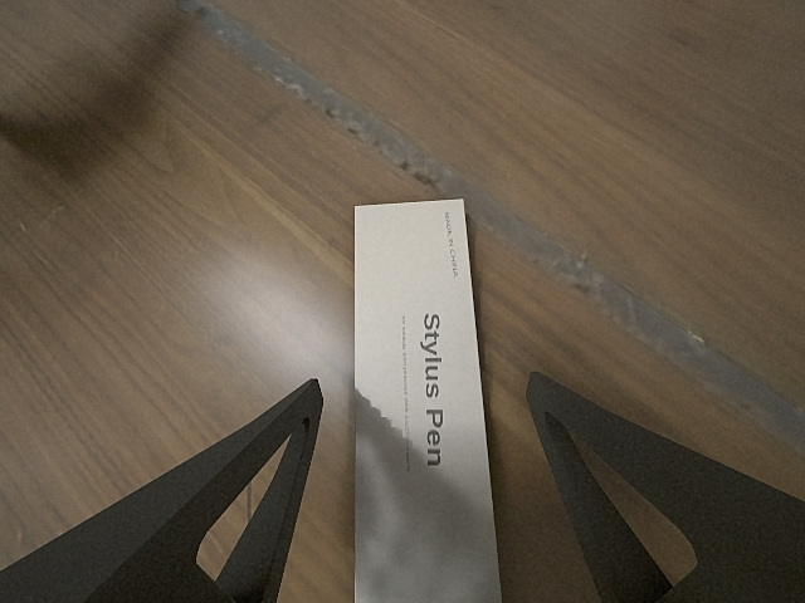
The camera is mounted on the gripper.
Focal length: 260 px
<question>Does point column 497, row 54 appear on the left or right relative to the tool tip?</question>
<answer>right</answer>
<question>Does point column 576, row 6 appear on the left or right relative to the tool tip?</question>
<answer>right</answer>
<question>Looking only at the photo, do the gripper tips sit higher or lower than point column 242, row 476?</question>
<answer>higher</answer>
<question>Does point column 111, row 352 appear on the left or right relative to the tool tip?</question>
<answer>left</answer>
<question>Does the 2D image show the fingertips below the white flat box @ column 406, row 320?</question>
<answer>yes</answer>
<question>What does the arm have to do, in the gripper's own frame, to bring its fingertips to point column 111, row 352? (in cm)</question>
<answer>17.3 cm to the left, 1.0 cm down, 3.2 cm forward</answer>
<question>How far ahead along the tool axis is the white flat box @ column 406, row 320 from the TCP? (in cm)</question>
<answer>2.6 cm</answer>
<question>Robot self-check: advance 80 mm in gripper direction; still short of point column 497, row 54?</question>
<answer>yes</answer>
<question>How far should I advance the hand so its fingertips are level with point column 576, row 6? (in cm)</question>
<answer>17.0 cm</answer>
